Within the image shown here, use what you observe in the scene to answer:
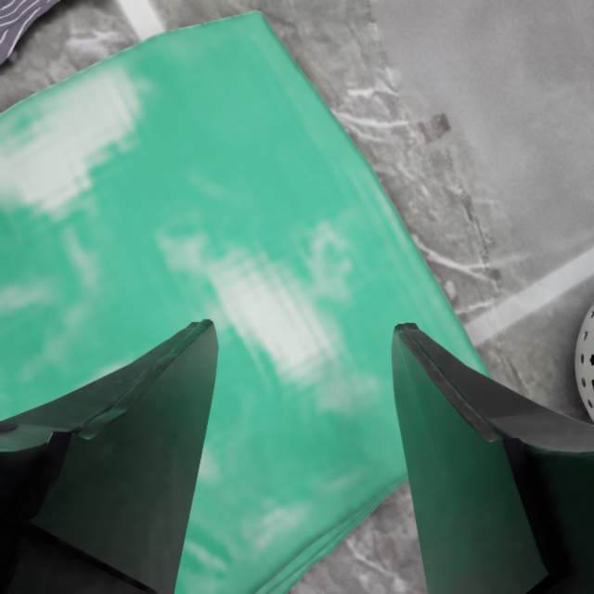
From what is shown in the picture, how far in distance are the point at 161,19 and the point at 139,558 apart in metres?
0.233

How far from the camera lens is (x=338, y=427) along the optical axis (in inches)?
10.29

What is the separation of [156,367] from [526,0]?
27.4 cm

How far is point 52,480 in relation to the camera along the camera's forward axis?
60 millimetres

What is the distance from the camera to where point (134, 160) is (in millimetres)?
239

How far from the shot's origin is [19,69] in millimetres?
238

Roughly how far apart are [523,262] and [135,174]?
198 mm

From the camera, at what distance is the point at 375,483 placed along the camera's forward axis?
266mm

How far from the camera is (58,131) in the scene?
0.234 metres

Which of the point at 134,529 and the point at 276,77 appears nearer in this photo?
the point at 134,529

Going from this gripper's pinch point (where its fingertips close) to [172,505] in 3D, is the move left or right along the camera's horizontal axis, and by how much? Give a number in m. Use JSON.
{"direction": "left", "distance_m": 0.027}

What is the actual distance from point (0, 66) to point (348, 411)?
0.731ft

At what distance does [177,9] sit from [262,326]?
0.151 meters

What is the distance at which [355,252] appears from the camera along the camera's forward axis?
0.257 meters

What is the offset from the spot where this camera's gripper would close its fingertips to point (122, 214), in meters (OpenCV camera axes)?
(-0.079, -0.041, 0.100)

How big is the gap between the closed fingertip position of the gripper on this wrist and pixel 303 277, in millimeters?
115

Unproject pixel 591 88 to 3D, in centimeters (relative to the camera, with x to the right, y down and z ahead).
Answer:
(15.3, -10.8, 27.9)

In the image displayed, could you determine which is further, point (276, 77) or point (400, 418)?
point (276, 77)

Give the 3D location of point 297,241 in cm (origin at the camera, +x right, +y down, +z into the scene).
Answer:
(0.0, -2.6, 25.3)

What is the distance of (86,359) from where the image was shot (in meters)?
0.242

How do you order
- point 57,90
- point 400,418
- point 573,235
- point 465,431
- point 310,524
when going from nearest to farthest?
point 465,431 → point 400,418 → point 57,90 → point 310,524 → point 573,235

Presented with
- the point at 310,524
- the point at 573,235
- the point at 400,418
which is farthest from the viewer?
the point at 573,235

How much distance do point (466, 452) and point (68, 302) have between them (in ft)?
0.676

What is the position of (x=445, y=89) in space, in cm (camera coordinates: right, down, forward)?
(7.4, -10.3, 26.7)

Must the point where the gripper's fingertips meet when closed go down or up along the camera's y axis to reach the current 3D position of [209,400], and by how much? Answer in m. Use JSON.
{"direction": "down", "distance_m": 0.022}

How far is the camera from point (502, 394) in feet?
0.288

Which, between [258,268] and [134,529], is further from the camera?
[258,268]
